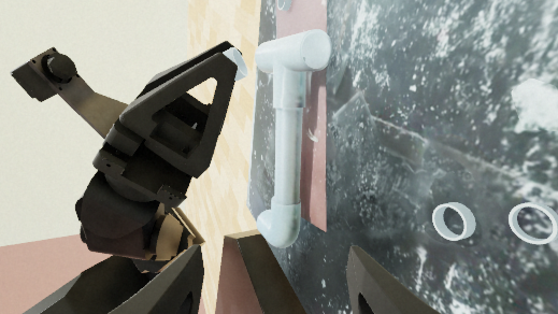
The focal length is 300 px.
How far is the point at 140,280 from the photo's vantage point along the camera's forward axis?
52.6 cm

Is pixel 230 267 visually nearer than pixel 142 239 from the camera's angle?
No

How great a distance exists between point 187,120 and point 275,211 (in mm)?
140

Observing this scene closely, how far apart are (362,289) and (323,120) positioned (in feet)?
0.682

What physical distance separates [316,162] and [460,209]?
150 mm

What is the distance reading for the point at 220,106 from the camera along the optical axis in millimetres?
197

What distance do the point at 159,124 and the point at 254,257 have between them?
0.321 m

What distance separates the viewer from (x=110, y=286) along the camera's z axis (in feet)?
1.607

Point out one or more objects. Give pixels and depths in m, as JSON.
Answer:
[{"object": "grey pipe assembly", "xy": [288, 132], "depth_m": 0.300}, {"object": "light grey ring", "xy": [545, 209], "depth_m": 0.131}, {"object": "white plastic ring", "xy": [442, 229], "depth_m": 0.175}]

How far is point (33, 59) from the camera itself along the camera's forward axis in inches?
7.43

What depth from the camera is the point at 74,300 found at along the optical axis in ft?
1.471

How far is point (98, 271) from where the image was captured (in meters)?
0.493

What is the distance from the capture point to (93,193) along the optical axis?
231mm

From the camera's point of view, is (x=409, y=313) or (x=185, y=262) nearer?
(x=409, y=313)

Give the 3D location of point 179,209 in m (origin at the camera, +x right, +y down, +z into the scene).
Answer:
(-0.193, 0.100, 0.566)

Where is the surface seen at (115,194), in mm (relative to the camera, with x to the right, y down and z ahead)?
(-134, 30, 239)

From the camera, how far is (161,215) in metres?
0.318

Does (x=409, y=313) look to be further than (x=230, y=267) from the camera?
No
